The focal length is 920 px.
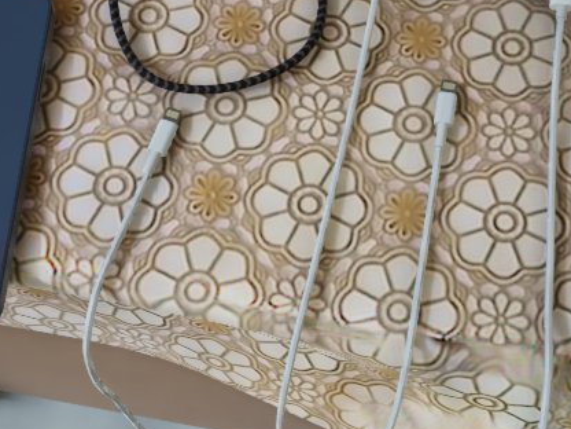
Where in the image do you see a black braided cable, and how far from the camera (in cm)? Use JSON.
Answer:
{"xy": [287, 62], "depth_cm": 38.0}

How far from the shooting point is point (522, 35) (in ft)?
1.267

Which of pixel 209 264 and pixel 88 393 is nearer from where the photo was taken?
pixel 209 264

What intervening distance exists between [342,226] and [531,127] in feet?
0.289

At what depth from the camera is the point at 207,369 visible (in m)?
0.425

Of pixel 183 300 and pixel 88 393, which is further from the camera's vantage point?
pixel 88 393

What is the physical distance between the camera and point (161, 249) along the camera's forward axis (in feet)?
1.176

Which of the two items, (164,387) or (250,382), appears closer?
(250,382)

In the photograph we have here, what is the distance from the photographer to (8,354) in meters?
0.601

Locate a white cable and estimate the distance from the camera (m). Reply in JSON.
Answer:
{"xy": [291, 358], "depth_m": 0.344}

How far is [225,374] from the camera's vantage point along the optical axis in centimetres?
42.1

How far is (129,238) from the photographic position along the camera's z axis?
1.183 feet

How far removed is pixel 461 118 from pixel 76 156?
157 mm

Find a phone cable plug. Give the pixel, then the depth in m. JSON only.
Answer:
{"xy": [449, 99], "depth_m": 0.372}

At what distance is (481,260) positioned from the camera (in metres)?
0.352

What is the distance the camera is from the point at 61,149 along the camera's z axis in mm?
375

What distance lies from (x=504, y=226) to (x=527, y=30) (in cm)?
8.9

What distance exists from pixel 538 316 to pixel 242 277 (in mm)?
114

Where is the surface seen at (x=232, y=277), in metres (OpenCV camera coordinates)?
(-0.020, 0.024, 0.354)

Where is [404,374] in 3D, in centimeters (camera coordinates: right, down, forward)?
(4.4, 6.0, 33.9)
